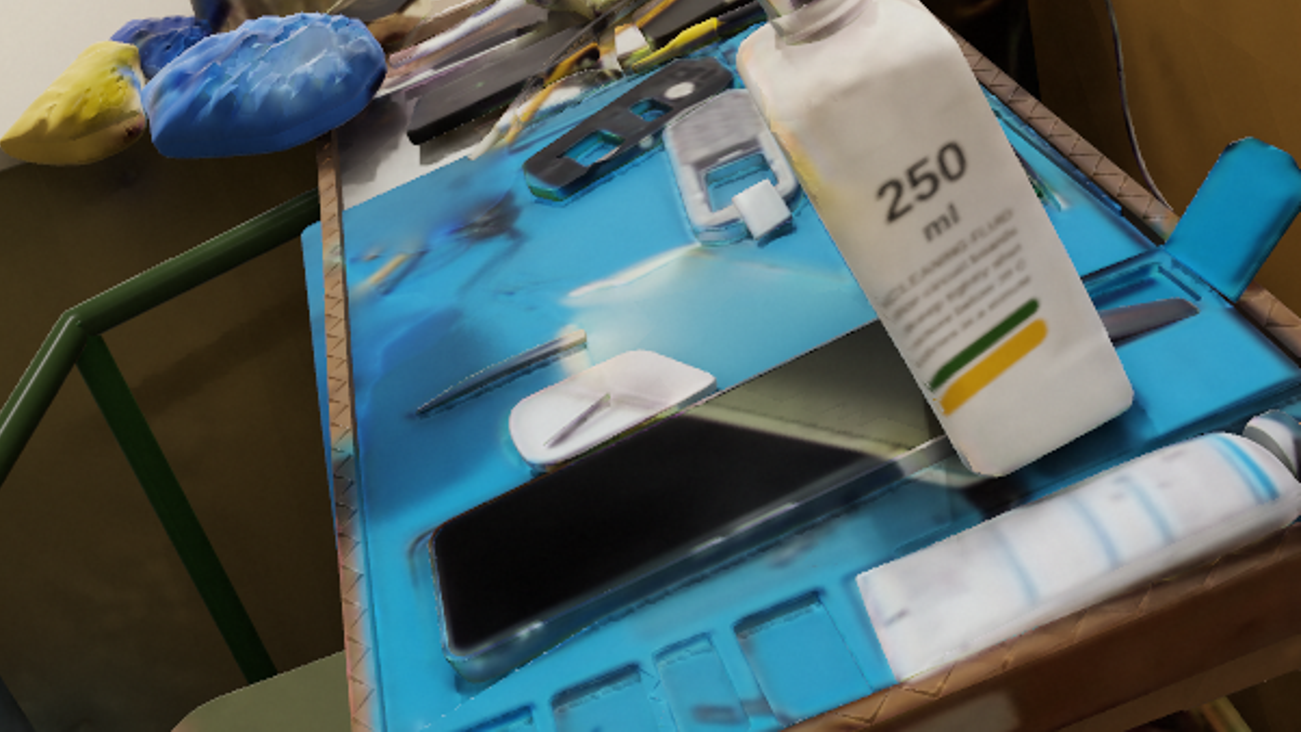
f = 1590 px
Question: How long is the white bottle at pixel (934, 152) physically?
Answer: Approx. 16.2 cm.

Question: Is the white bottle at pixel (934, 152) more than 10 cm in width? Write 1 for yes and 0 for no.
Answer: 0

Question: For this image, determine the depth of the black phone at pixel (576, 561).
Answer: Approx. 54.6 cm.

